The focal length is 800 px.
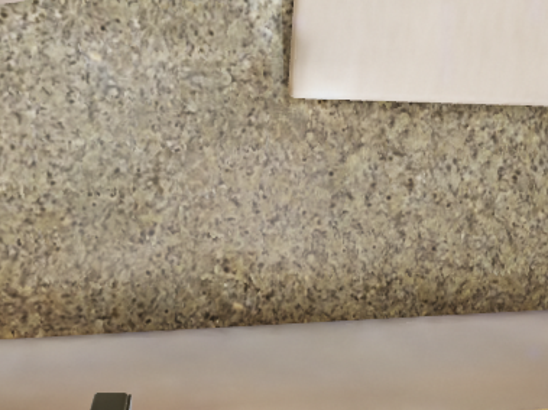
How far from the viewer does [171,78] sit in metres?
0.77

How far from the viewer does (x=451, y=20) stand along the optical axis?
33.16 inches

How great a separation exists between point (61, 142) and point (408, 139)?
1.190ft

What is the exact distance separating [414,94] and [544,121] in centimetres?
17.6

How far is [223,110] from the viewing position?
0.79 m

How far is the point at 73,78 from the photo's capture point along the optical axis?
0.74 metres

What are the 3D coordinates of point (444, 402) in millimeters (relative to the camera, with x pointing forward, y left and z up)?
(601, -125, -146)

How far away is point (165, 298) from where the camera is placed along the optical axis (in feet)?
2.58

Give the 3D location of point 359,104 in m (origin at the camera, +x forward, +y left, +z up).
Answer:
(0.842, -0.087, 0.103)

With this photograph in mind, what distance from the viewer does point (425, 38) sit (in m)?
0.84

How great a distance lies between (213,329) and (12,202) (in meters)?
0.23

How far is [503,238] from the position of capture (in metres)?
0.92

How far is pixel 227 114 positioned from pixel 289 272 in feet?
0.57

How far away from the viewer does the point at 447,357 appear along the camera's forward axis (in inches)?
28.58

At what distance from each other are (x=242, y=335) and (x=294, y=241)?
11.5 centimetres

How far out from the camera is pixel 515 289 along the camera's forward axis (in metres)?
0.93

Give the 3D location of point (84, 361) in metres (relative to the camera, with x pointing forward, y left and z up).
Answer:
(0.670, 0.162, -0.134)
